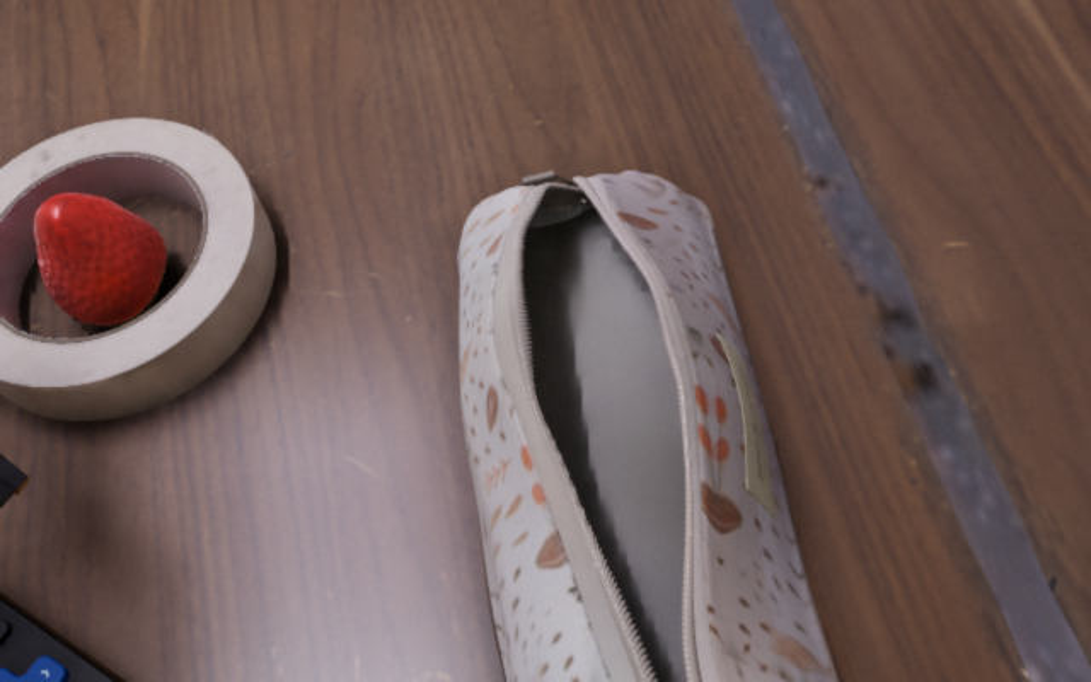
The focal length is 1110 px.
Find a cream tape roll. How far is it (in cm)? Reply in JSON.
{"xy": [43, 370], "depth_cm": 36.0}
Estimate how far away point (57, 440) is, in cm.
37.5
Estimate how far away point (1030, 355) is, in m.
0.354
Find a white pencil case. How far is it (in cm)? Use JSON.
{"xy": [616, 369], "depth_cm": 36.6}
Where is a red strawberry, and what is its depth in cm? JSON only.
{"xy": [96, 236], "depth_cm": 36.7}
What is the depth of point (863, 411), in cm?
35.0
